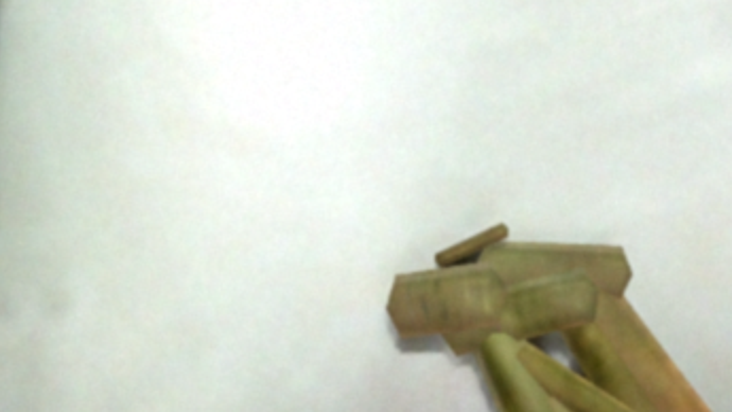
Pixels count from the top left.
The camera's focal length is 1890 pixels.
Where along the depth axis is point (68, 396), counting from the camera (cm)? Reply in plain English. -> Roughly 15.9 centimeters.
Where along the depth axis is point (726, 275), counting from the camera (cm)? Reply in plain English. -> Roughly 16.1 centimeters.
Where along the depth axis is point (181, 162), counting from the camera (cm)? Reply in plain English. -> Roughly 16.3 centimeters.
Where along the depth axis is point (37, 396), counting from the camera (cm)? Reply in plain English. -> Roughly 15.9 centimeters.
